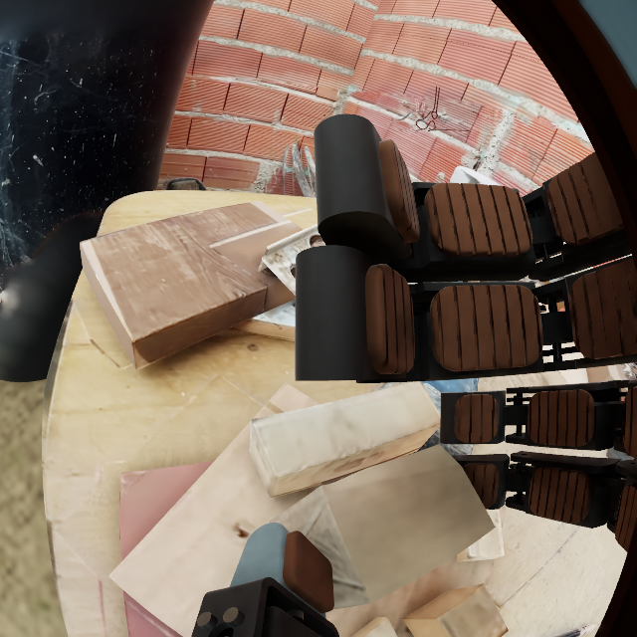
**Question:** Camera-to-pale wood block at [386, 422] range? [inches]
**Answer:** Its depth is about 5.4in.

**Question:** closest to cam between the surface at [406, 560] and the surface at [234, 25]?
**Answer:** The surface at [406, 560] is nearer.

**Question:** What is the direct line distance between the surface at [103, 58] and the pale wood block at [386, 422]? [inches]
**Answer:** The distance is about 29.2in.

**Question:** How long would a straight line from the surface at [622, 406] to the surface at [406, 560] be? [inches]
**Answer:** 3.0in or so.

**Question:** From this vantage point, how far off is the surface at [195, 36]? [inches]
**Answer:** 23.8in, roughly.

**Question:** between the surface at [622, 406] and the surface at [133, 292] which is further from camera
**Answer:** Farther: the surface at [133, 292]

